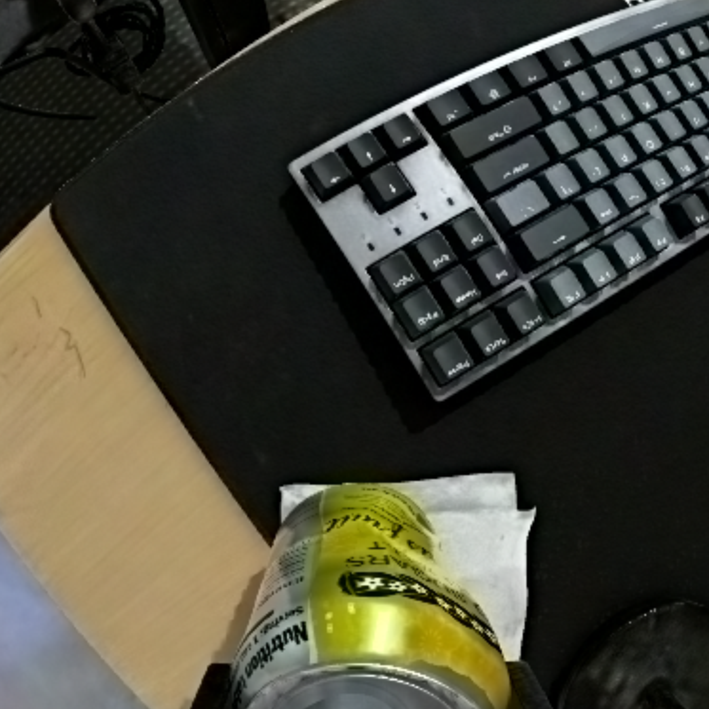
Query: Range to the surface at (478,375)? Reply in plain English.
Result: The camera is separated from the surface at (478,375) by 10 in.
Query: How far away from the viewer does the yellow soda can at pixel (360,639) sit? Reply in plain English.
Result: The estimated depth of the yellow soda can at pixel (360,639) from the camera is 4 in.
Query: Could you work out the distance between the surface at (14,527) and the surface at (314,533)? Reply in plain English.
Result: The distance separating the surface at (14,527) and the surface at (314,533) is roughly 9 in.
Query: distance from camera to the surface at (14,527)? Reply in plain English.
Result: The surface at (14,527) is at a depth of 11 in.
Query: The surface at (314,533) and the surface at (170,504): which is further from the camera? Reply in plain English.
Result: Of the surface at (314,533) and the surface at (170,504), the more remote from the camera is the surface at (170,504).
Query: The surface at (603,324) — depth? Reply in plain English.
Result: From the viewpoint of this photo, the surface at (603,324) is 11 in away.
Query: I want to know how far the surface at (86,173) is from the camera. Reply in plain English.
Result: The surface at (86,173) has a depth from the camera of 11 in.
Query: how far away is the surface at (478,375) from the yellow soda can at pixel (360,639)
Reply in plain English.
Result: The estimated distance from the surface at (478,375) to the yellow soda can at pixel (360,639) is 7 in.
